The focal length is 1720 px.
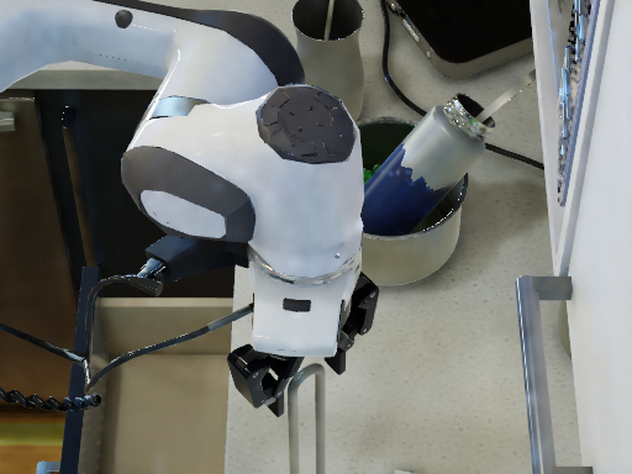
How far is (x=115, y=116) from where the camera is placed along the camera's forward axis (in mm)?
2199

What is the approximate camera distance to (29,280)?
2.451 metres

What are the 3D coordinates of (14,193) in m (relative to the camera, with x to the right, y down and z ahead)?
(-0.403, -0.059, 2.300)

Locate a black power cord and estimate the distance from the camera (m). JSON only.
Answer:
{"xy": [388, 79], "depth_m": 2.075}

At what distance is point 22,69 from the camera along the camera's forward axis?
4.388ft

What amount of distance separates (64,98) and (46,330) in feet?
1.618

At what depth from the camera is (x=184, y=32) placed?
1311mm

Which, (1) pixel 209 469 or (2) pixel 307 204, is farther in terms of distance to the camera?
(1) pixel 209 469

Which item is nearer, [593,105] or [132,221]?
[593,105]

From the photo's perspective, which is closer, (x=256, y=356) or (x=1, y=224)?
(x=256, y=356)

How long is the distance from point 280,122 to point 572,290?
24.1 cm

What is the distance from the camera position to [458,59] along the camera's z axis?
6.747ft

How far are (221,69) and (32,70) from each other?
0.553ft

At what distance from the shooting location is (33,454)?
282.6cm

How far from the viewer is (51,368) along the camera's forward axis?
103.29 inches

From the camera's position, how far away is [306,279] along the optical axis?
128.5cm

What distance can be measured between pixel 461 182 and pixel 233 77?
0.650m

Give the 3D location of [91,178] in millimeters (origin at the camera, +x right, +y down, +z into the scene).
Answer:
(-299, -78, 2294)
